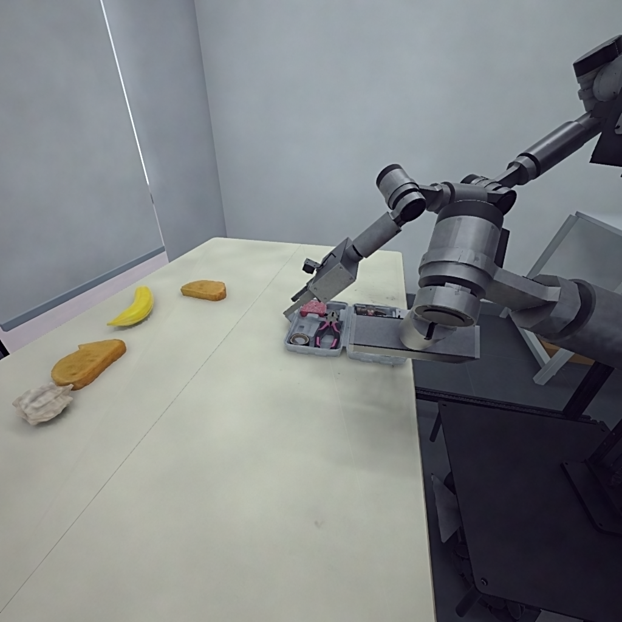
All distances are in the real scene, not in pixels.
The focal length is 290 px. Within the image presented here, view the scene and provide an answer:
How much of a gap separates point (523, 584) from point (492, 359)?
4.298ft

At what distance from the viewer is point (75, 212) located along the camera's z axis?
1.088 meters

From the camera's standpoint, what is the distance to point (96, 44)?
1.088 metres

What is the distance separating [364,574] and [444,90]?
204.4 centimetres

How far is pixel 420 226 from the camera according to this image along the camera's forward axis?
1.946 m

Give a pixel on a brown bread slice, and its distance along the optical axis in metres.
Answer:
(75, 372), 0.516 metres

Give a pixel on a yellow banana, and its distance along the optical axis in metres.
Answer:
[129, 316], 0.660 metres

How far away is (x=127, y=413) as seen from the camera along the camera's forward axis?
18.42 inches

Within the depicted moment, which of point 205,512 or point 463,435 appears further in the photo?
point 463,435

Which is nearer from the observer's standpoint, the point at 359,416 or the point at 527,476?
the point at 359,416

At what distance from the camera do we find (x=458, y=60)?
1.504 meters

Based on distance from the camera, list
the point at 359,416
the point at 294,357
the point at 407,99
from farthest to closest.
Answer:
the point at 407,99 → the point at 294,357 → the point at 359,416

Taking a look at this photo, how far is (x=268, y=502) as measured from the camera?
0.356 metres

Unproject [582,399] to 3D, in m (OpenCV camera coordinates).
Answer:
(1.048, 0.341, 1.131)

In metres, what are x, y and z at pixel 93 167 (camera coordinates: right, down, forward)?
(-0.841, -0.553, 1.133)

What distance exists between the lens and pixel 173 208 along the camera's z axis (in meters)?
1.671

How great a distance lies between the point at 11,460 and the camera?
39.9cm

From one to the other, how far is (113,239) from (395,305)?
3.977 ft

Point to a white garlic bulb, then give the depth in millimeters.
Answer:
(31, 407), 426 millimeters

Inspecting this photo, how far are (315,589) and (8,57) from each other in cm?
144.6
